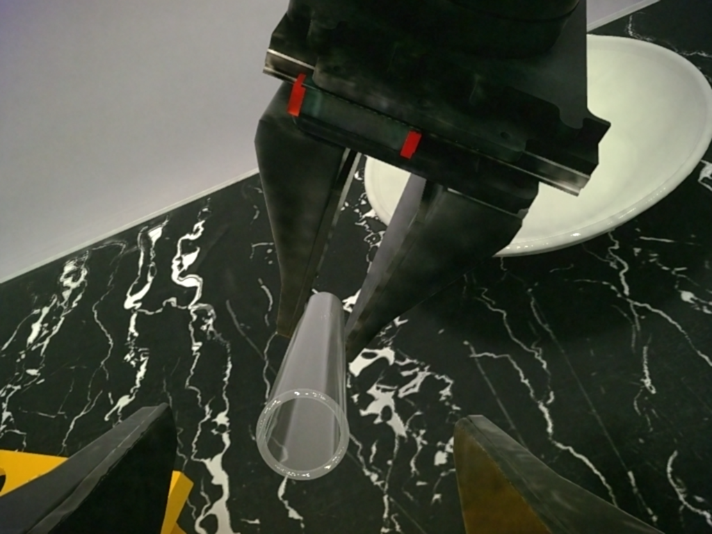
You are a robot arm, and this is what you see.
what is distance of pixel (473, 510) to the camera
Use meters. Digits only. 0.131
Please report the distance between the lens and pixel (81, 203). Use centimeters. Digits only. 63.3
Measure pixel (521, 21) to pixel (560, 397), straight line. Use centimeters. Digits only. 22.3
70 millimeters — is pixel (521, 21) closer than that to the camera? No.
